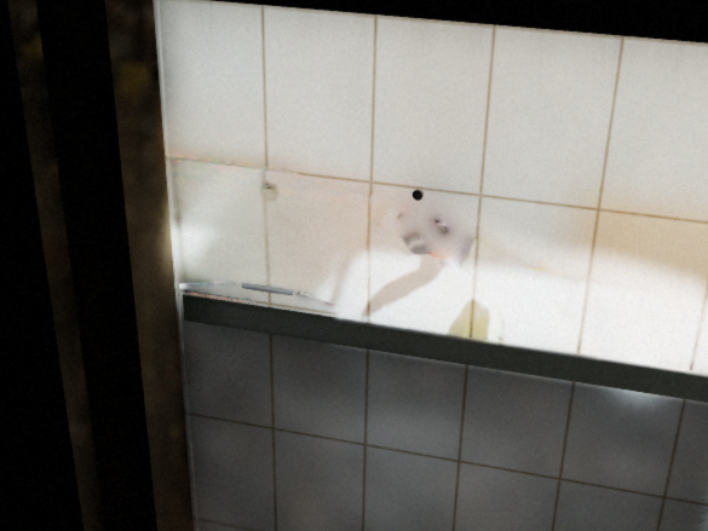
Input: How far is point x=56, y=530 from where the picture was taken?
Options: 2.14 m | 3.97 m | 13.70 m | 7.37 m
Output: 2.14 m
Input: Range to point x=110, y=188?
Options: 0.85 m | 1.81 m | 3.84 m | 8.17 m
Output: 1.81 m
Input: Does point x=95, y=277 appear closer to the camera than point x=182, y=511 in this picture?
Options: No | Yes
Output: Yes
